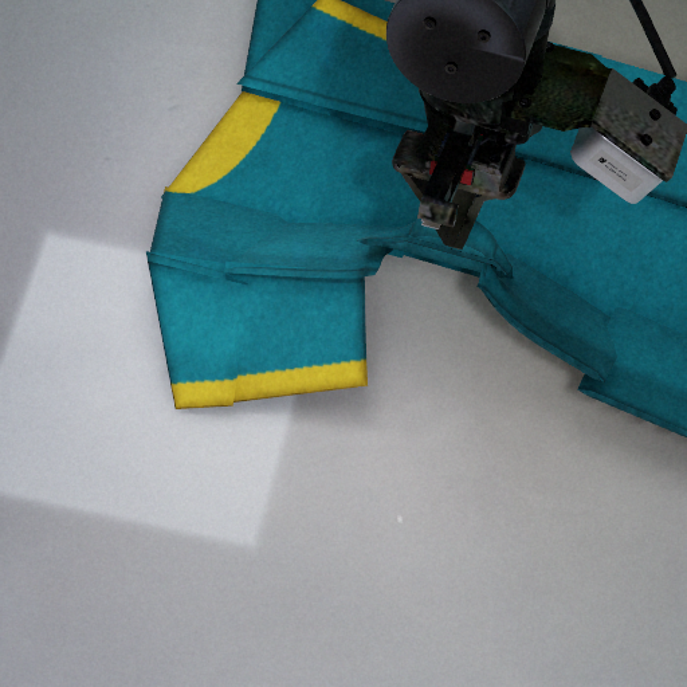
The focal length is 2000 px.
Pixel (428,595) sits 102.8 centimeters from the camera.
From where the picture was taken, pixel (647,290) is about 111.6 centimeters away.
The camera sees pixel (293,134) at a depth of 117.1 centimeters.
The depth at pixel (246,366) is 107.3 centimeters.
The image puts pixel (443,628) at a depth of 101.9 centimeters.
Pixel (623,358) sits 107.1 centimeters from the camera.
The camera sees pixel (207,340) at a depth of 107.4 centimeters.
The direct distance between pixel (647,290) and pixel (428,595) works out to 22.1 centimeters.
